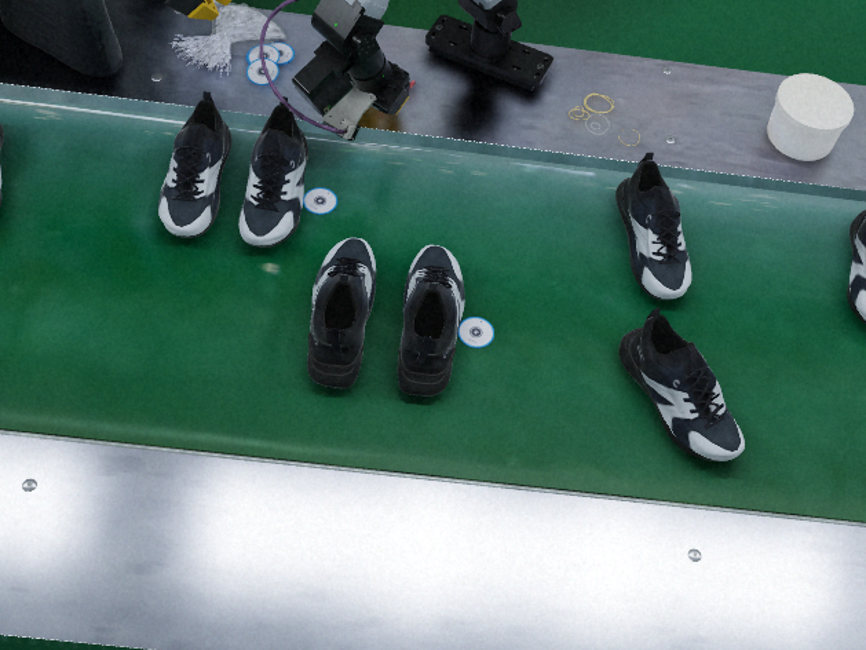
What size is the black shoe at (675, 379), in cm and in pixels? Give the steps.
True size ≈ 20.0 cm
Edge pixels: (641, 327), (727, 459)
Size in pixels = √((727 − 641)² + (459 − 327)²) = 158 px
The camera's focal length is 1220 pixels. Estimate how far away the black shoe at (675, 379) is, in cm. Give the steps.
Depth = focal length × true size / size in pixels = 1220 × 20.0 / 158 = 154.4 cm
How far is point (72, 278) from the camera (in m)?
1.642
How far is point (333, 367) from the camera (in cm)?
155.6
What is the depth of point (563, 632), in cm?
139.2
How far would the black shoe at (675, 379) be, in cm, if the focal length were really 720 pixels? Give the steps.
Depth = focal length × true size / size in pixels = 720 × 20.0 / 158 = 91.1 cm
